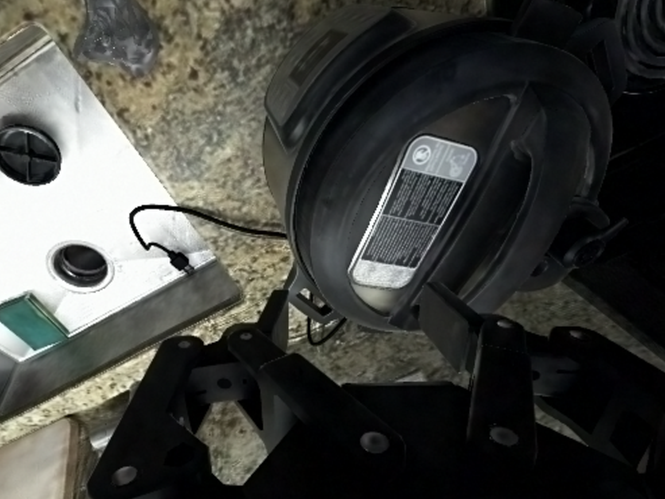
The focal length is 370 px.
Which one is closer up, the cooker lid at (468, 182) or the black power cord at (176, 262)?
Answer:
The cooker lid sits closer.
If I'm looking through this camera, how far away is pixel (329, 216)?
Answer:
About 25.3 centimetres.
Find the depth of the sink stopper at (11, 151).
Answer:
Approximately 46.4 centimetres.
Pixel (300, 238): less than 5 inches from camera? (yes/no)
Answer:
No.
